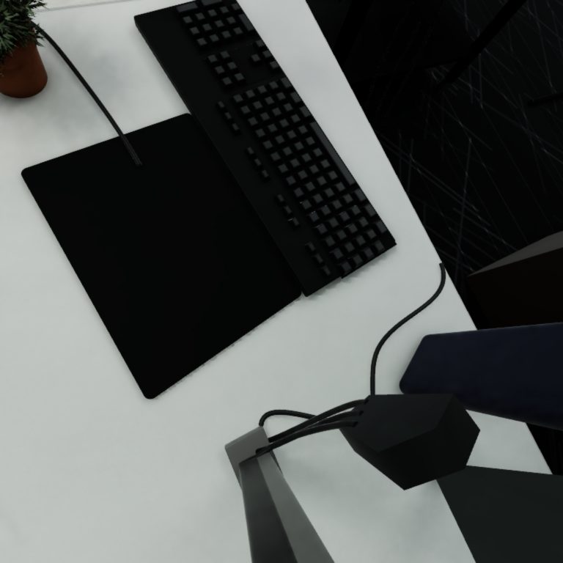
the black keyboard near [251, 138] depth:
0.44 m.
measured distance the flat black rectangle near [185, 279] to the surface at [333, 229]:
0.20 m.
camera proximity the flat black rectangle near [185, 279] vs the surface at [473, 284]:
The flat black rectangle near [185, 279].
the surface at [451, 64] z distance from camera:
1.68 m.
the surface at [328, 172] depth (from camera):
0.45 m.
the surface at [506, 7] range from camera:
1.22 m.
